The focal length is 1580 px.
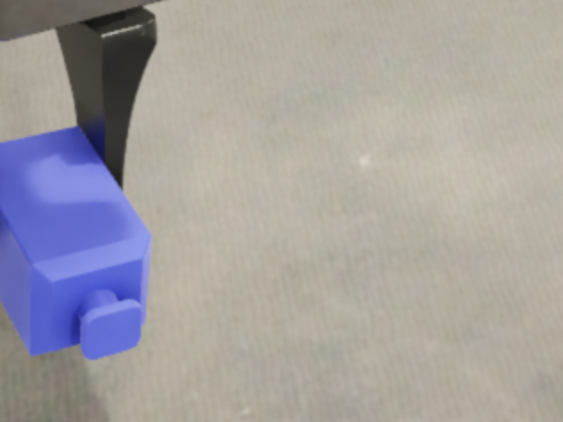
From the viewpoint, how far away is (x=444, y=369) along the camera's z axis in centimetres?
66.2

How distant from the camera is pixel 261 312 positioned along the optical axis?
67.2 cm

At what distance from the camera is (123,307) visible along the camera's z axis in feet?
1.816

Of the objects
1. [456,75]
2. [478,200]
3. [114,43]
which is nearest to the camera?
[114,43]

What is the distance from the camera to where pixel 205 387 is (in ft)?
2.108

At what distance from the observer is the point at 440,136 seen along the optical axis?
75.8 cm

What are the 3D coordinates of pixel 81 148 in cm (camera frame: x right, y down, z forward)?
(-7.6, -2.4, 59.9)

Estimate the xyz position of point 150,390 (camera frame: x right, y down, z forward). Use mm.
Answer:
(-53, 73, 638)

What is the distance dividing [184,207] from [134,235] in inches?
5.70

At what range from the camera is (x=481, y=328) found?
26.73 inches

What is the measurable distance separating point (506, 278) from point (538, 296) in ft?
0.053

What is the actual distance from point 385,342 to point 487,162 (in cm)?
12.4

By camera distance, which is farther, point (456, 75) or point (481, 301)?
point (456, 75)

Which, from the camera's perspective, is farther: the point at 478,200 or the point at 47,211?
the point at 478,200

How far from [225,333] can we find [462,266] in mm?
114

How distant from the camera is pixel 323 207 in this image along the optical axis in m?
0.718

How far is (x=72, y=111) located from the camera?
0.743 meters
